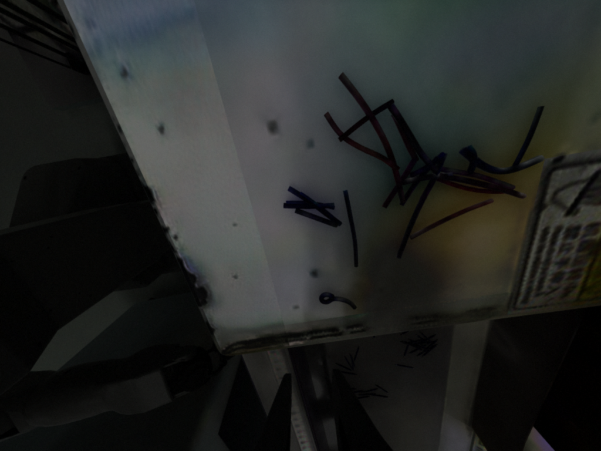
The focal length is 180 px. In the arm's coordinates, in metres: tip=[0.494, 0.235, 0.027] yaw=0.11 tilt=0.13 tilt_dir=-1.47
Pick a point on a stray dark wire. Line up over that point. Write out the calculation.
Stray dark wire: at (352, 222)
Spot straight below the gripper: (309, 335)
Offset right in the image ~ 0.018 m
Offset up in the image ~ 0.073 m
Image right, in the arm's axes = (cos(yaw), sin(yaw)) = (cos(0.11), sin(0.11)) = (0.994, 0.110)
Image up, in the arm's axes = (-sin(yaw), cos(yaw)) = (-0.110, 0.994)
Move = offset right * image right + offset up * image up = 0.018 * (0.994, 0.110) + 0.073 * (-0.110, 0.994) = (0.010, 0.075) m
New position = tip + move = (0.494, 0.235) + (0.010, 0.075) = (0.504, 0.310) m
Distance to move = sqrt(0.010**2 + 0.075**2) = 0.076 m
Lined up to begin with (within 0.02 m)? 0.076 >= 0.02, so no
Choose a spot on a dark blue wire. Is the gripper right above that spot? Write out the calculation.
Dark blue wire: at (483, 165)
Spot straight below the gripper: (309, 335)
Offset right in the image ~ 0.068 m
Offset up in the image ~ 0.098 m
Image right, in the arm's axes = (cos(yaw), sin(yaw)) = (cos(0.11), sin(0.11)) = (0.994, 0.110)
Image up, in the arm's axes = (-sin(yaw), cos(yaw)) = (-0.110, 0.994)
Move = offset right * image right + offset up * image up = 0.068 * (0.994, 0.110) + 0.098 * (-0.110, 0.994) = (0.057, 0.105) m
New position = tip + move = (0.494, 0.235) + (0.057, 0.105) = (0.551, 0.340) m
Distance to move = sqrt(0.057**2 + 0.105**2) = 0.119 m
Lined up (within 0.02 m)? 0.119 >= 0.02, so no
